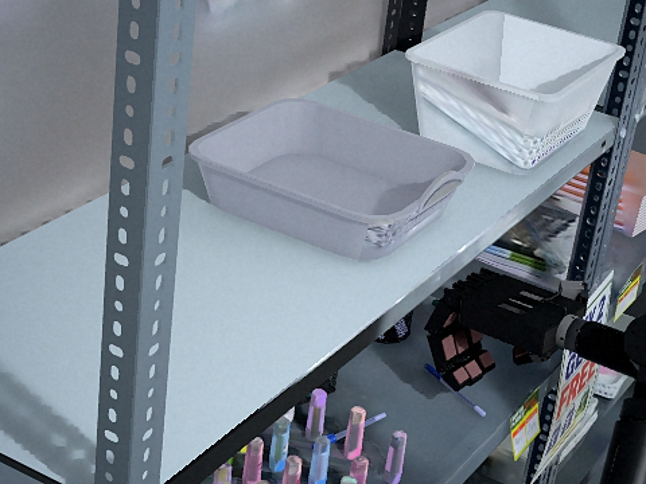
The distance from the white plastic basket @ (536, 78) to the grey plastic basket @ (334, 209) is 0.59 m.
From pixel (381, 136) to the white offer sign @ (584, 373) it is 0.70 m.
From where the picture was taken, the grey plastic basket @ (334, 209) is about 1.54 m away.
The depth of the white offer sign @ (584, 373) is 2.27 m.
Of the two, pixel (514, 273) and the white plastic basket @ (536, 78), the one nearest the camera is the white plastic basket @ (536, 78).
